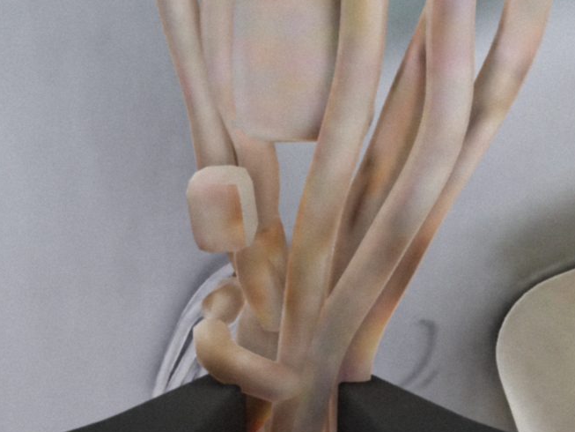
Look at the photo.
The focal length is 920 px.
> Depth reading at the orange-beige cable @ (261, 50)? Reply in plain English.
Estimated at 7.3 cm.
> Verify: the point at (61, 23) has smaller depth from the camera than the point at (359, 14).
nope
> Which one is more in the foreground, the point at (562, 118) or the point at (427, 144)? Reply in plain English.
the point at (427, 144)
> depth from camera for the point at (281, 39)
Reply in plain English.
Around 7.2 cm.
